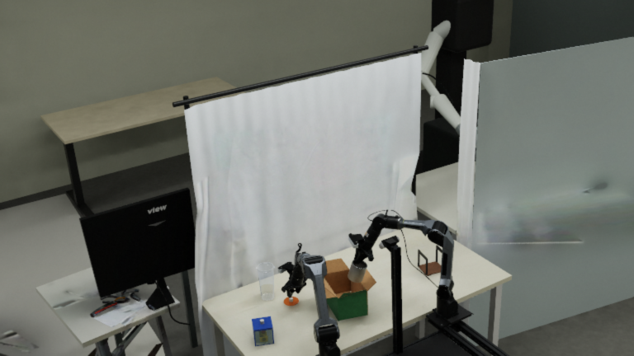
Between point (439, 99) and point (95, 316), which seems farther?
point (439, 99)

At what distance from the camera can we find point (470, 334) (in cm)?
326.2

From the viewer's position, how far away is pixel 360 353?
14.303 feet

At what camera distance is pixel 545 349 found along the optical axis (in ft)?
14.16

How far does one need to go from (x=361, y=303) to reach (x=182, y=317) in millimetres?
1751

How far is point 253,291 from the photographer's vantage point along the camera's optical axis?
365.0cm

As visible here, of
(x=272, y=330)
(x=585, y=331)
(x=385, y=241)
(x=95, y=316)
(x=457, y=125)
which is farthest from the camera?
(x=457, y=125)

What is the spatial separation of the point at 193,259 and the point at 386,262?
38.45 inches

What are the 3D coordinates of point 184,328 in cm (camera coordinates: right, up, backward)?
(-82.2, -93.5, -464.9)

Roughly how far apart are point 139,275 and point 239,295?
1.596ft

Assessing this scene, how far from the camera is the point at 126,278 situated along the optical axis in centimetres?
351.6

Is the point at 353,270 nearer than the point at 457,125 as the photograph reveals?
Yes

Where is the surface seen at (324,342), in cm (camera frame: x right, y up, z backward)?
(3.2, -66.7, -303.6)

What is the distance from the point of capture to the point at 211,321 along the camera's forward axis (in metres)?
3.61

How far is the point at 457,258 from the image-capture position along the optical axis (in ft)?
12.61

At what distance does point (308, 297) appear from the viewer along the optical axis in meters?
3.58

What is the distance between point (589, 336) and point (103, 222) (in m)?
2.86
